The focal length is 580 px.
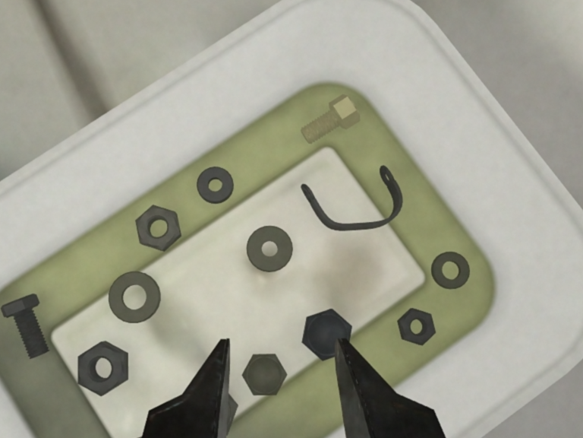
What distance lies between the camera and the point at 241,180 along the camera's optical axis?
208mm

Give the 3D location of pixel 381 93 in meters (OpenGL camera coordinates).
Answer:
(0.031, 0.043, -0.205)

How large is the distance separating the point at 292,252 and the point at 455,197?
2.31 inches

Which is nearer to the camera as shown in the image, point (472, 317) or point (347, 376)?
point (347, 376)

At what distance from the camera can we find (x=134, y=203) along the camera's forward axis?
8.03 inches

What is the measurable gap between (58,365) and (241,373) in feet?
0.20

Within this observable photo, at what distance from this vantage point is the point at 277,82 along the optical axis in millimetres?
199

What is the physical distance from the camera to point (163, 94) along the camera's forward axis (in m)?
0.17

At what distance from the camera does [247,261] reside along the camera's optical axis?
0.659 ft

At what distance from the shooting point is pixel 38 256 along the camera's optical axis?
19.4cm

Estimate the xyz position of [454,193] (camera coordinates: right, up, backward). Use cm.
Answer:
(5.5, 0.9, -20.2)

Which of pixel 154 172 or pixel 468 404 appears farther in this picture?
pixel 154 172

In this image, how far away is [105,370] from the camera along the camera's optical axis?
19.2 cm

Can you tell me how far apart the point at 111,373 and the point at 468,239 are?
12.9 cm

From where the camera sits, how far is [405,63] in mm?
186

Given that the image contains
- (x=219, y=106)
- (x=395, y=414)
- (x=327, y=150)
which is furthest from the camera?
(x=327, y=150)

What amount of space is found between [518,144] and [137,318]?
0.13 m

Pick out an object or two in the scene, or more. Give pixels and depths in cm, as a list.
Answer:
- brown bolt [345,116]: 20.3 cm
- short dark bolt [32,301]: 18.9 cm
- washer [283,252]: 20.0 cm
- dark hexagonal fastener [324,324]: 18.8 cm
- hex nut [92,354]: 18.5 cm
